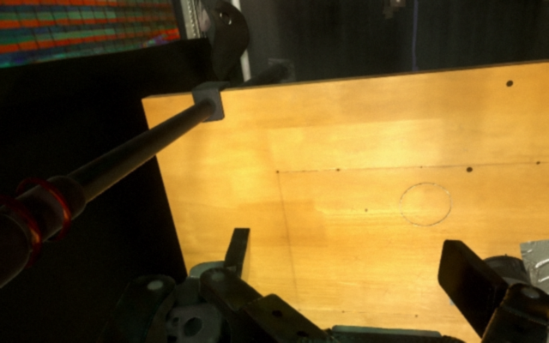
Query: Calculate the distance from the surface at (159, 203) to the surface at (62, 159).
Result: 260 millimeters
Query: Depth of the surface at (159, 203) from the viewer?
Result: 829 millimeters
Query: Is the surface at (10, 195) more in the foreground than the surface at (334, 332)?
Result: no
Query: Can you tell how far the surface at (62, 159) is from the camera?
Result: 609 millimeters
